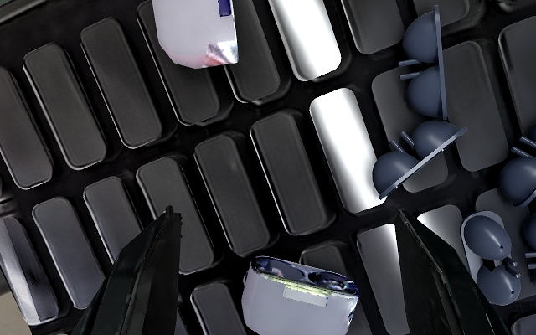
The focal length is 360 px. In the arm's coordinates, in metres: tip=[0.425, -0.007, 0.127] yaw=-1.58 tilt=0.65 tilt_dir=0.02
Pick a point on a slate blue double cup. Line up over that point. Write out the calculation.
Slate blue double cup: pixel (500, 283)
Spot straight below the gripper: (281, 178)
Error right in the picture ≈ 0.105 m
Error up in the picture ≈ -0.048 m
Picture right, in the arm's axes = (cos(yaw), sin(yaw)) = (cos(-1.58), sin(-1.58)) = (-0.009, -1.000)
Picture up, in the arm's axes = (-sin(yaw), cos(yaw)) = (1.000, -0.009)
Move = error right × picture right + error up × picture up = 0.105 × (-0.009, -1.000) + (-0.048) × (1.000, -0.009) = (-0.049, -0.105) m
Goal = tip + move = (0.425, -0.007) + (-0.049, -0.105) = (0.376, -0.112) m
Length of the move = √((-0.049)² + (-0.105)²) = 0.116 m
Lined up to begin with (within 0.02 m)? 0.116 ≥ 0.02, so no
